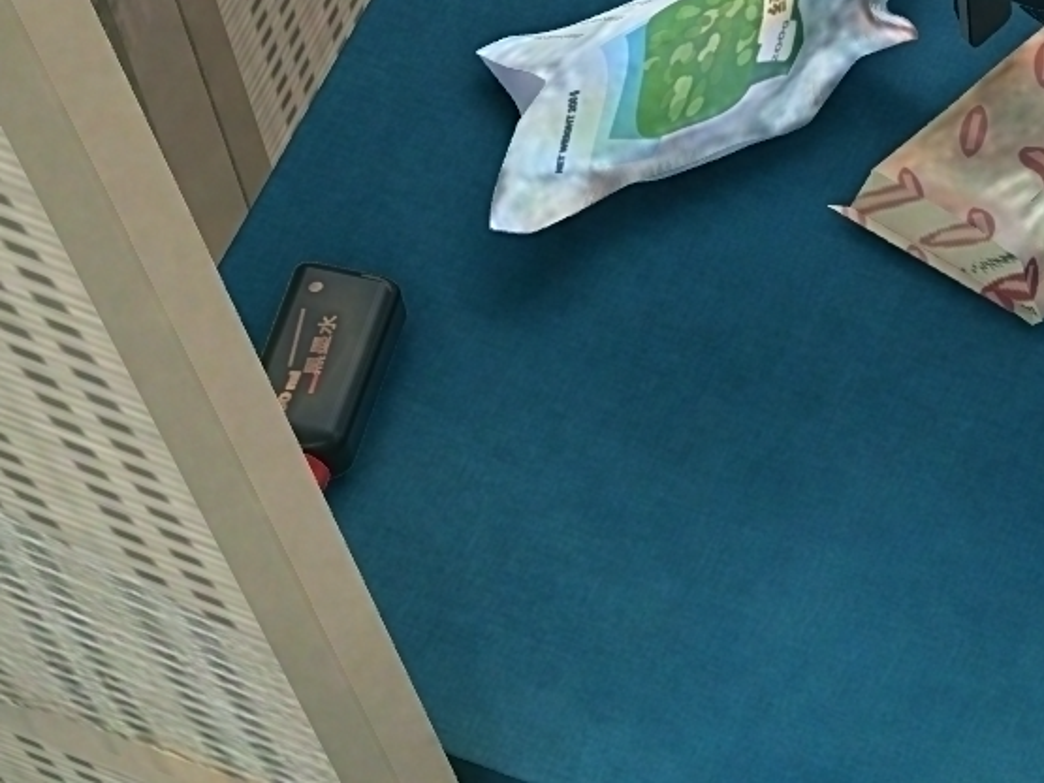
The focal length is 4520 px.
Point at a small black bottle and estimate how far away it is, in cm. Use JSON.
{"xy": [326, 351], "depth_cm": 174.3}
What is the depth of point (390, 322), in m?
1.756
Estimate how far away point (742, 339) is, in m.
1.774
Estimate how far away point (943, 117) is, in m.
1.783
